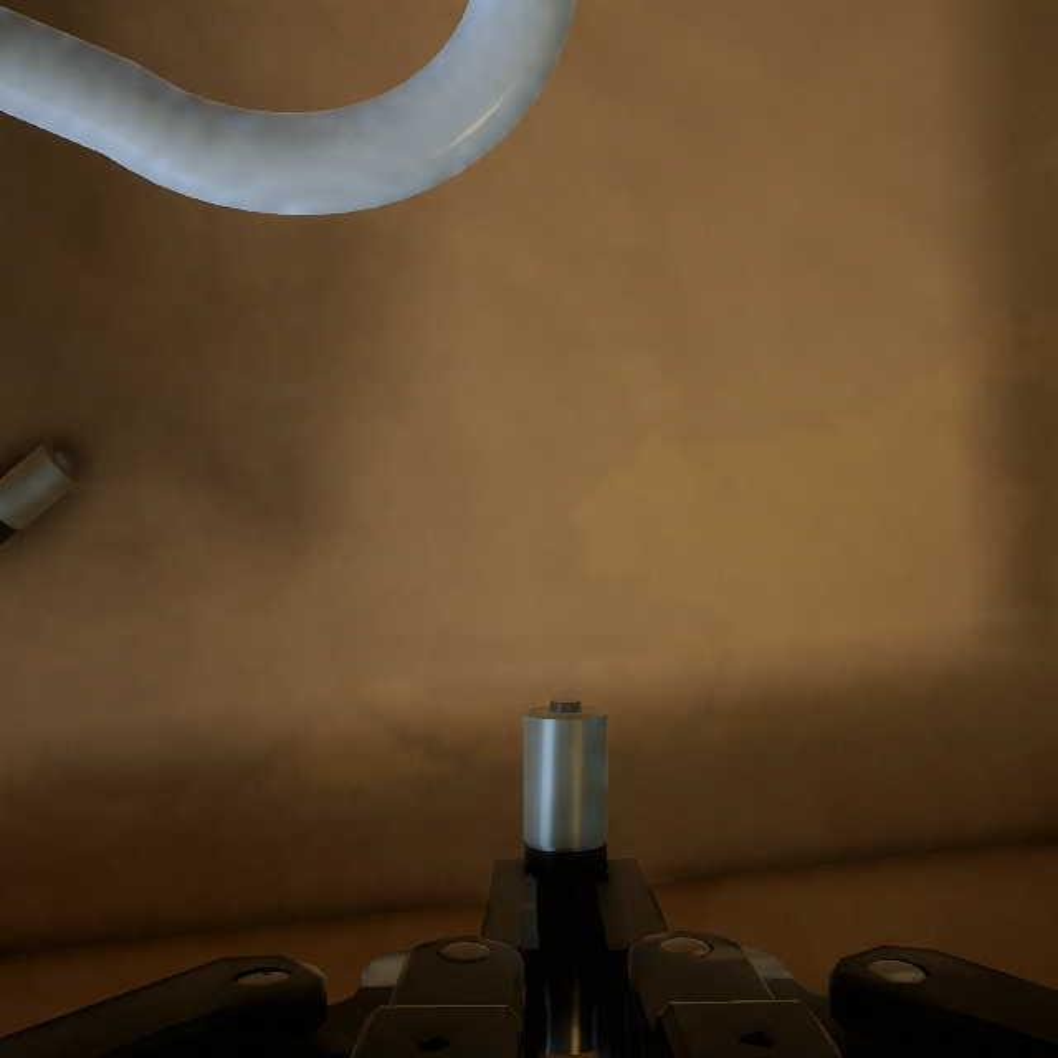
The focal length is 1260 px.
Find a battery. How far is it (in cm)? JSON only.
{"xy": [33, 493], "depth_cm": 26.2}
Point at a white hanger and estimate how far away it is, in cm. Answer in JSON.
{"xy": [192, 162], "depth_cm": 9.8}
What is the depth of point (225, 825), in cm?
28.5
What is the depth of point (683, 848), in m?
0.286
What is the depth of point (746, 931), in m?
0.260
